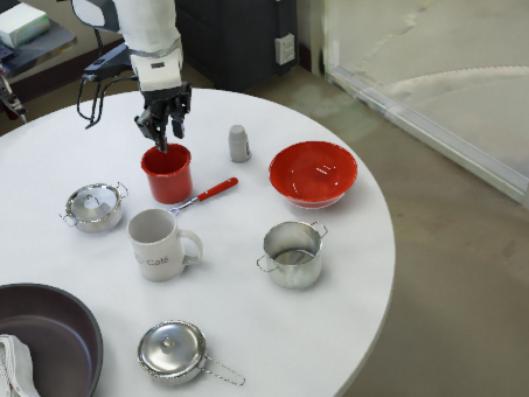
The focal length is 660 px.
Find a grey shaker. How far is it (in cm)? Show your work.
Position in the image: (235, 154)
Edge pixels: (238, 124), (241, 163)
Span in pixels = √((241 - 238)² + (163 - 124)²) = 39 px
Physical span ≈ 7.8 cm
Depth = focal length · physical span / span in pixels = 660 · 7.8 / 39 = 132.0 cm
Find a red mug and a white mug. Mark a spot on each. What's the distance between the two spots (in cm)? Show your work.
Red mug: at (175, 179), depth ≈ 118.4 cm
White mug: at (152, 256), depth ≈ 104.5 cm
Gap across the image ≈ 12.2 cm
Depth gap = 118.4 - 104.5 = 13.9 cm
Distance = √(gap across the image² + depth gap²) = √(12.2² + 13.9²) = 18.5 cm
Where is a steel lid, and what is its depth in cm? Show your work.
Position in the image: (178, 338)
Edge pixels: (137, 349), (202, 349)
Span in pixels = 202 - 137 = 65 px
Physical span ≈ 9.6 cm
Depth = focal length · physical span / span in pixels = 660 · 9.6 / 65 = 97.5 cm
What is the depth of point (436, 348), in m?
1.811
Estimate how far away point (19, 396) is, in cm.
91.7
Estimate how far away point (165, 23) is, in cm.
102.0
